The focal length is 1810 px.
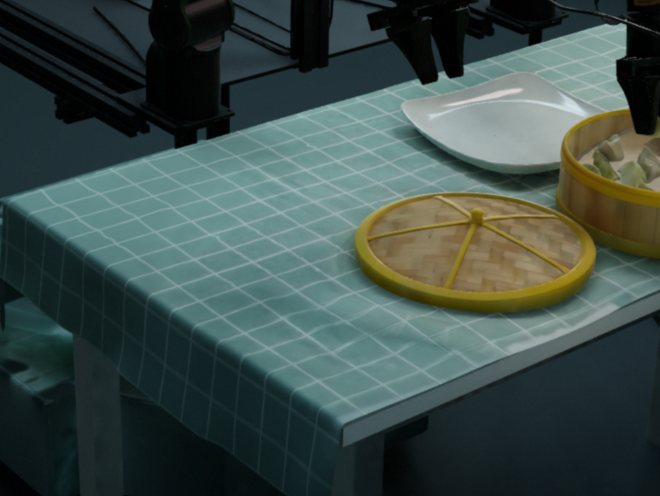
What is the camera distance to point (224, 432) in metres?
1.788

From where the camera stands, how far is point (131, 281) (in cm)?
187.3

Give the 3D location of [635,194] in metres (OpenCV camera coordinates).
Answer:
(0.327, -0.057, 1.929)

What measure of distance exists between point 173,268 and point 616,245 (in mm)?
481

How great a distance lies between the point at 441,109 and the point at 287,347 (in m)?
0.615

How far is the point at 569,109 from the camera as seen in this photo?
229.2 cm

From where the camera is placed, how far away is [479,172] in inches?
84.27

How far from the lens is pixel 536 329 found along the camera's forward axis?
5.933ft

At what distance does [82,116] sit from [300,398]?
82.1 centimetres

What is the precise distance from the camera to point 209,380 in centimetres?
178.7

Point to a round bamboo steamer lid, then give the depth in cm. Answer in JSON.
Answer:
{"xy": [409, 257], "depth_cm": 188.7}

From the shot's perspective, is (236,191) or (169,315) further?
(236,191)

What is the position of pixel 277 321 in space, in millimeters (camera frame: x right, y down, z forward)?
(-53, 73, 1807)

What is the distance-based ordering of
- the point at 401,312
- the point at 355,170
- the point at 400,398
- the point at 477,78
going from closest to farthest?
the point at 400,398 < the point at 401,312 < the point at 355,170 < the point at 477,78

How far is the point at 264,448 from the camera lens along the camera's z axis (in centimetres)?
174.1

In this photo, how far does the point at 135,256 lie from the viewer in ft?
6.312

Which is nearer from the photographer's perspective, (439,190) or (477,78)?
(439,190)

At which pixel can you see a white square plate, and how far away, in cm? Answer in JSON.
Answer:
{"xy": [488, 132], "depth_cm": 222.9}

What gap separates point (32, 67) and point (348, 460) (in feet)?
2.956
